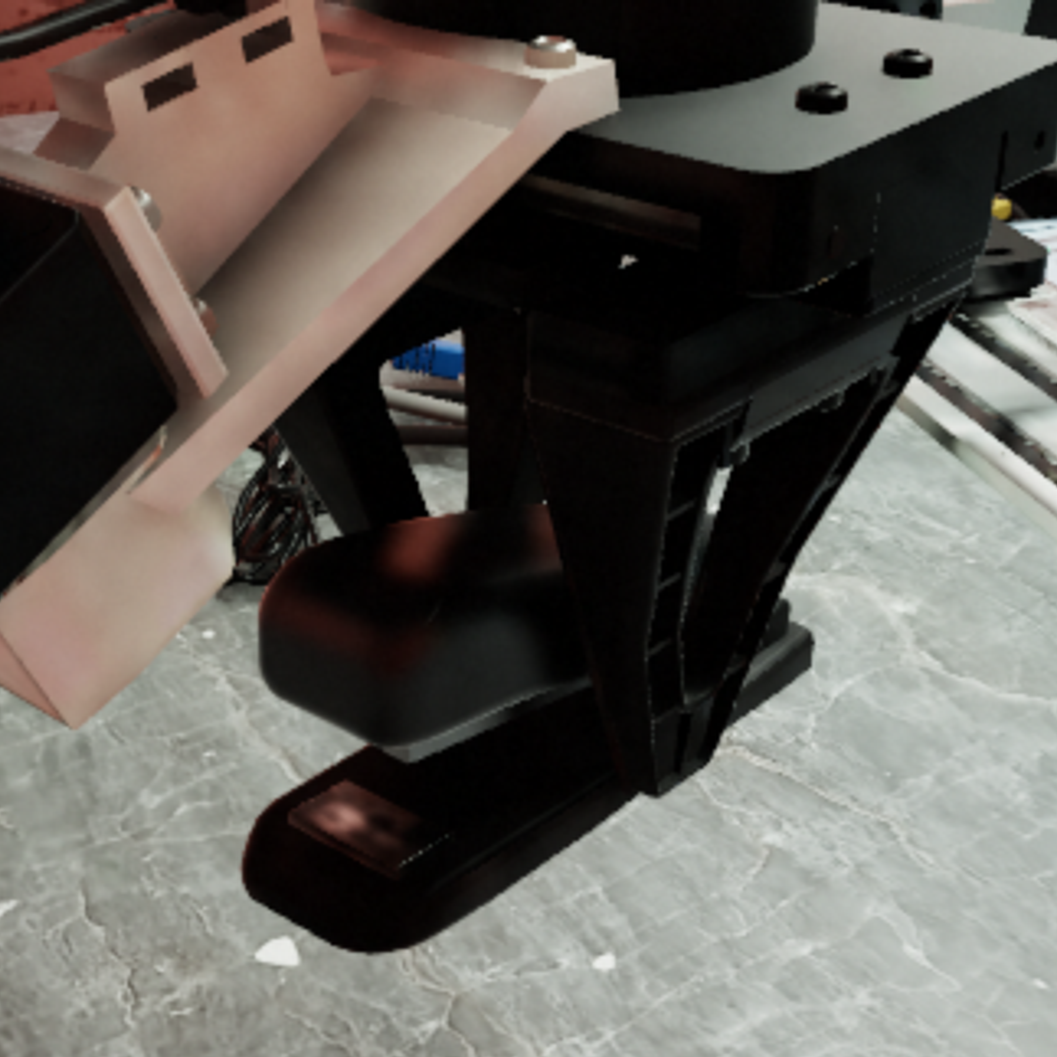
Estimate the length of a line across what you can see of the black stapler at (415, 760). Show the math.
Physical size ~ 5.2 cm
Edge pixels: (343, 537), (466, 916)
Size in pixels = sqrt((466 - 343)**2 + (916 - 537)**2) = 398 px
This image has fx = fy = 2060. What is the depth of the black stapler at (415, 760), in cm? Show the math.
Depth = focal length * physical size / size in pixels = 2060 * 5.2 / 398 = 26.9 cm
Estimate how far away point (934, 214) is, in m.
0.229
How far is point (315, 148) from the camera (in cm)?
22.0
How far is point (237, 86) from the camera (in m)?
0.209
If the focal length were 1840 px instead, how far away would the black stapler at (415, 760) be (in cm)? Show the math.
Depth = focal length * physical size / size in pixels = 1840 * 5.2 / 398 = 24.0 cm
